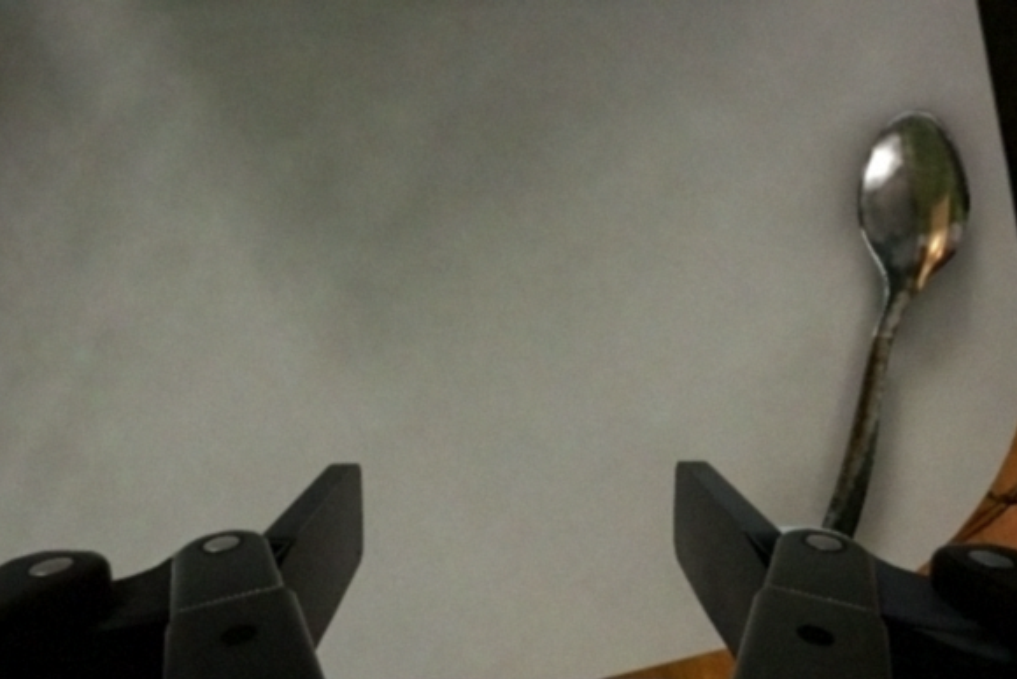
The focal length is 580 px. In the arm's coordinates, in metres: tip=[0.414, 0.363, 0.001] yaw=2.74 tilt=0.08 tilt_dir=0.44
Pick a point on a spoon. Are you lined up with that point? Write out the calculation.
Spoon: pixel (912, 151)
Spot straight below the gripper: (527, 409)
Error right in the picture ≈ 0.112 m
Error up in the picture ≈ 0.081 m
Picture right, in the arm's axes = (cos(yaw), sin(yaw)) = (cos(2.74), sin(2.74)) = (-0.920, 0.391)
Picture up, in the arm's axes = (-sin(yaw), cos(yaw)) = (-0.391, -0.920)
Move = error right * picture right + error up * picture up = 0.112 * (-0.920, 0.391) + 0.081 * (-0.391, -0.920) = (-0.135, -0.031) m
New position = tip + move = (0.414, 0.363) + (-0.135, -0.031) = (0.279, 0.332) m
Length of the move = sqrt((-0.135)^2 + (-0.031)^2) = 0.139 m
Lined up (within 0.02 m)? 0.139 >= 0.02, so no
